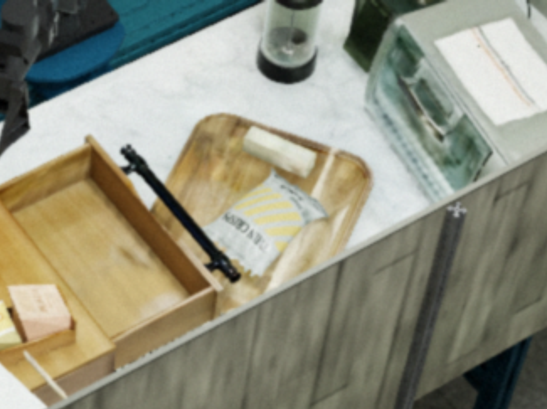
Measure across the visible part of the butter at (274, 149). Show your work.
Real span ≈ 12.4 cm
Opposite edges: (244, 136), (313, 166)
Span in the image = √((313 − 244)² + (166 − 136)²) = 75 px
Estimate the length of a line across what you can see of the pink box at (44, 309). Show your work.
Real span ≈ 8.1 cm
Opposite edges: (13, 315), (65, 306)
Span in the image = √((65 − 13)² + (315 − 306)²) = 53 px
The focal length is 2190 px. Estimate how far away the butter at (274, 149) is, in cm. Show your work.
Distance from the camera = focal length × real span / span in the image = 2190 × 12.4 / 75 = 362.1 cm
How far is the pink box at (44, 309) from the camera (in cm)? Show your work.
Distance from the camera = focal length × real span / span in the image = 2190 × 8.1 / 53 = 334.7 cm
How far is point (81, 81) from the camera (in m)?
3.843
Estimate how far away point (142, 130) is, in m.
3.689
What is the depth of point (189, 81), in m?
3.752
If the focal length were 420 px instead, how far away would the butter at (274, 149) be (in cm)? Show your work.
Distance from the camera = focal length × real span / span in the image = 420 × 12.4 / 75 = 69.4 cm
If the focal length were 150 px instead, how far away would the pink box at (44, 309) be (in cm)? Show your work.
Distance from the camera = focal length × real span / span in the image = 150 × 8.1 / 53 = 22.9 cm
